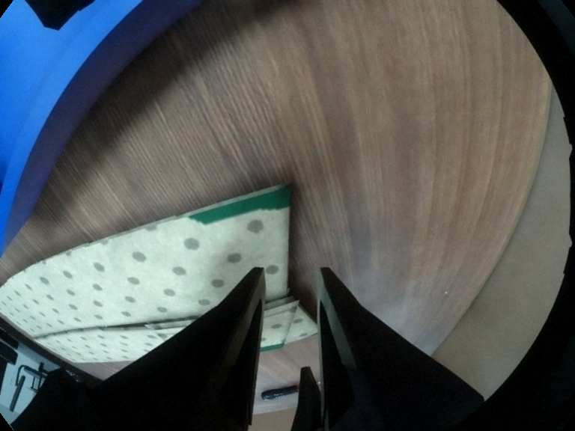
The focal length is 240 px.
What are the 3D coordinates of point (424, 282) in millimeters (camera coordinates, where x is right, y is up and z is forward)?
(146, -72, 222)

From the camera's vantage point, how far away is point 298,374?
341 millimetres

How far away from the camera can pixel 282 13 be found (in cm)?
7.1

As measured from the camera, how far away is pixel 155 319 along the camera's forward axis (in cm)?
15.9

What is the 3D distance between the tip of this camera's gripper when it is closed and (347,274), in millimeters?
93

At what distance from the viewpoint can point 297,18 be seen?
73 millimetres

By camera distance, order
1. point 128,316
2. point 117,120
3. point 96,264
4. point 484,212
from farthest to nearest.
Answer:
point 484,212, point 128,316, point 96,264, point 117,120

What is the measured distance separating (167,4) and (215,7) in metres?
0.027

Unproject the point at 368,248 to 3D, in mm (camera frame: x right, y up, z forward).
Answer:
(58, -24, 164)

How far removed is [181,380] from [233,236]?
0.092 metres

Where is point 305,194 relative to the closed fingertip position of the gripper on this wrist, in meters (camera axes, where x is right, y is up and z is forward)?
(0.008, 0.039, 0.027)

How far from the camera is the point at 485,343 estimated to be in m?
0.301

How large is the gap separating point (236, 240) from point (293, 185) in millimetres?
41

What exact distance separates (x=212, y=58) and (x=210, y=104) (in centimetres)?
2.0

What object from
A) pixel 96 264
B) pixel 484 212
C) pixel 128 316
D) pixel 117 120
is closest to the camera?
pixel 117 120

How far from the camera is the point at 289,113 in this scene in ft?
0.322

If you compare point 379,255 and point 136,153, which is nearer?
point 136,153

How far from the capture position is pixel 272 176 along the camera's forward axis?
0.380 feet

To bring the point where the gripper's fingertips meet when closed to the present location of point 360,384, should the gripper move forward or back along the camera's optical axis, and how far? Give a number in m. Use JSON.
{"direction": "back", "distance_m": 0.062}

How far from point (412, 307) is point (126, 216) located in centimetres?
30.8

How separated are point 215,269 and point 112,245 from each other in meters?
0.063

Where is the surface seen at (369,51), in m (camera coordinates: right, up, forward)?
(0.036, 0.073, 0.085)

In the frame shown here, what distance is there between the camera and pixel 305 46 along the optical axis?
0.266ft

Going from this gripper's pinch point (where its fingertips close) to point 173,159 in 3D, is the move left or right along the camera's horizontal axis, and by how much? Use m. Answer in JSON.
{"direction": "left", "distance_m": 0.054}

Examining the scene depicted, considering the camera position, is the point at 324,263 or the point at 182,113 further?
the point at 324,263

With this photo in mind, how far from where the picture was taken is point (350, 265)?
0.172 metres

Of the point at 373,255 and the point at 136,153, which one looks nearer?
the point at 136,153
